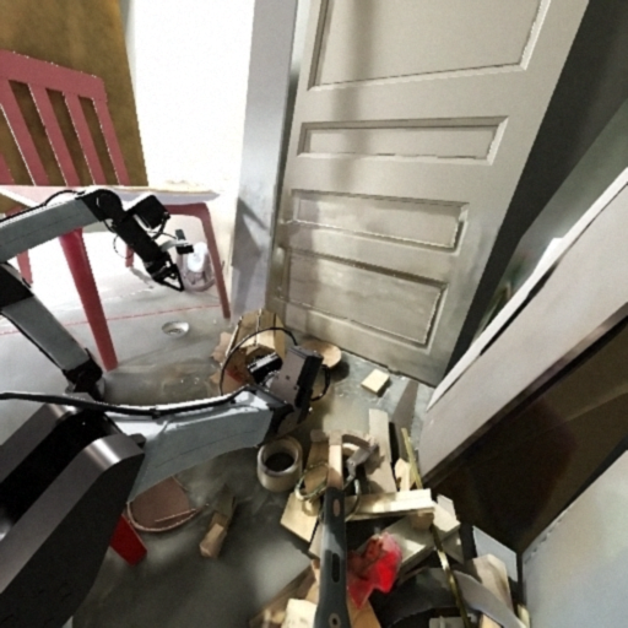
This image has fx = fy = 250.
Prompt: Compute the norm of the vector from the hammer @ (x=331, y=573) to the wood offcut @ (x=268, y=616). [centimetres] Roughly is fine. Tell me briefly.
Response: I get 14 centimeters.

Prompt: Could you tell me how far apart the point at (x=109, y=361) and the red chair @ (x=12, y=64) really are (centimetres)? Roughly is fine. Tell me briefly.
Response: About 111 centimeters apart.

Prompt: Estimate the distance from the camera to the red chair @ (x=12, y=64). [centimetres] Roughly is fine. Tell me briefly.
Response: Close to 90 centimeters.

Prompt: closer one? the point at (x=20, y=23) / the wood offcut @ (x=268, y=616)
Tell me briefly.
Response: The wood offcut @ (x=268, y=616) is nearer the lens.

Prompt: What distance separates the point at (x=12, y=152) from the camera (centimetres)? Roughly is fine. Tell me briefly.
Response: Estimated at 99 centimeters.

